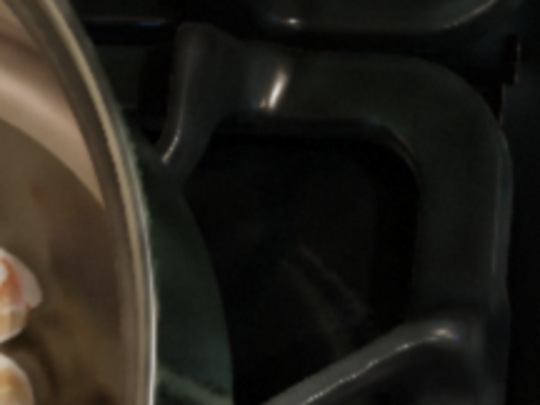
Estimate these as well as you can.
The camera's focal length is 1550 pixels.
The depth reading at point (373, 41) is 33.3 cm.
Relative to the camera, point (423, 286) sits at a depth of 31.4 cm.
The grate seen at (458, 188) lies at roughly 31.7 cm from the camera.
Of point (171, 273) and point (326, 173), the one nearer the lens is point (171, 273).
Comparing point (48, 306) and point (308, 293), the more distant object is point (308, 293).
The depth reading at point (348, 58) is 32.7 cm.
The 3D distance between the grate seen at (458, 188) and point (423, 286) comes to 2.1 cm.
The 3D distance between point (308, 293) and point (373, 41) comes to 5.8 cm.
